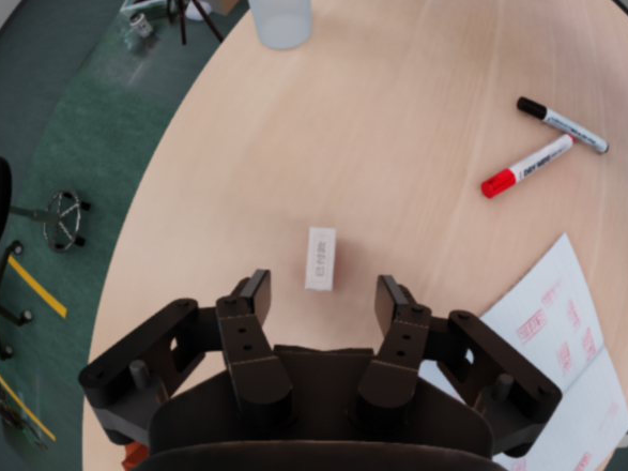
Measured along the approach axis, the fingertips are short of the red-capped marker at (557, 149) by 9.5 centimeters.
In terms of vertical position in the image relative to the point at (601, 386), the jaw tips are further up.
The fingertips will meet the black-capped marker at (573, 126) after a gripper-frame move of 27.2 centimeters to the right, 13.0 centimeters up and 10.8 centimeters forward.
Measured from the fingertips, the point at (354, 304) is 7.5 centimeters away.
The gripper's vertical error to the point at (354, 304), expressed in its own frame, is 3.9 centimeters down.
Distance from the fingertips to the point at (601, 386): 35.2 centimeters.
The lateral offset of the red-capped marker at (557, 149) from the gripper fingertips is 23.2 centimeters to the right.
